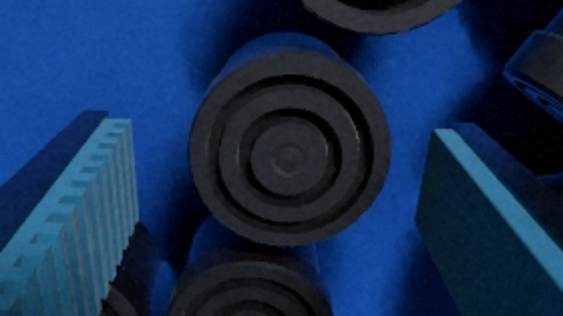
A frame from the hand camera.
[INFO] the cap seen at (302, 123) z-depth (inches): 3
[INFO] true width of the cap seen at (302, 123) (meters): 0.03
